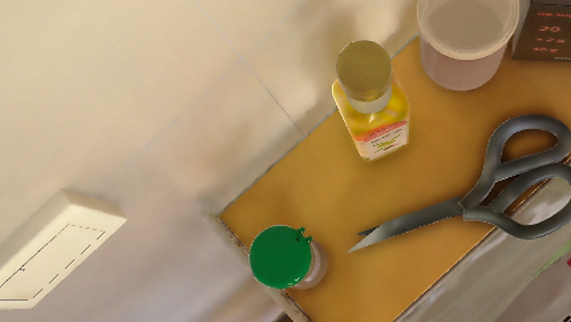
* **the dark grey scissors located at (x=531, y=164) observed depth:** 62.2 cm.
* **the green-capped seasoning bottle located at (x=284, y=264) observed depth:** 54.1 cm.
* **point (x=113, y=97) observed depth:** 41.5 cm.
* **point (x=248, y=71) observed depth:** 51.4 cm.
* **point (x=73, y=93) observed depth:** 38.4 cm.
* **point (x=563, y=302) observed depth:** 87.8 cm.
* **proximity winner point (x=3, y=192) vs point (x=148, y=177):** Point (x=3, y=192).
